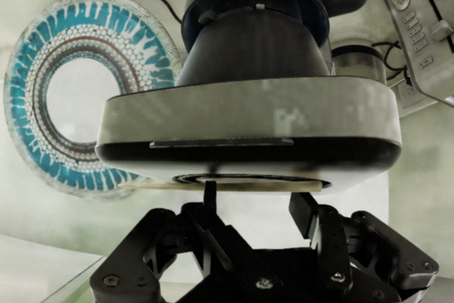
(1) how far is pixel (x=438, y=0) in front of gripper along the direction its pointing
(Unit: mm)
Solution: 97
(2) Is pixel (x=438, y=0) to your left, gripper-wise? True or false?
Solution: false
